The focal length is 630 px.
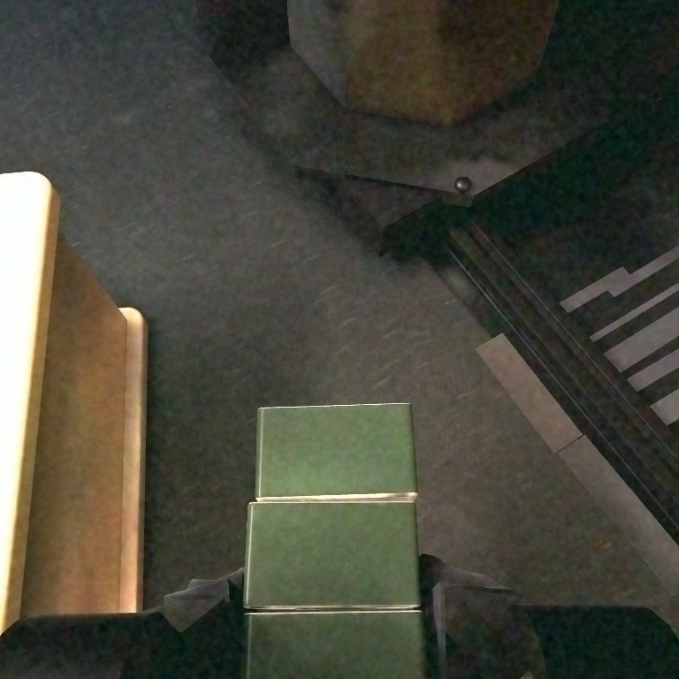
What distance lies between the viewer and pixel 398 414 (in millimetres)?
143

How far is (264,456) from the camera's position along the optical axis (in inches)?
5.51

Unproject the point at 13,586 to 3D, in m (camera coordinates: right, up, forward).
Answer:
(-0.081, -0.062, 0.157)

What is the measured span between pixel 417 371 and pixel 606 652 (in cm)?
21.6

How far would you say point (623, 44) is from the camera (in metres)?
0.331

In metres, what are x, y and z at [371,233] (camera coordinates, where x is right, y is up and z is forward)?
(0.015, 0.050, 0.297)

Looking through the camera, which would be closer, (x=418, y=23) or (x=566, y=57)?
(x=418, y=23)

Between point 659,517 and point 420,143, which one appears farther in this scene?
point 420,143

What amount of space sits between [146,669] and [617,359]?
0.266 meters

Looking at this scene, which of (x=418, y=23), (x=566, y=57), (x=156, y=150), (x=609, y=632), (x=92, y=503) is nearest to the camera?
(x=609, y=632)

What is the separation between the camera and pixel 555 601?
0.826 feet

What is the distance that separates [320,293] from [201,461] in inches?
3.92

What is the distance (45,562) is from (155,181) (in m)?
0.220

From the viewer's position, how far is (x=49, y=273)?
0.649 ft

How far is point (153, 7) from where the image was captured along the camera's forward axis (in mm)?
403

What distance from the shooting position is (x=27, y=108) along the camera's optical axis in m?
0.366

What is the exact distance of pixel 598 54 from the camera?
1.058 feet
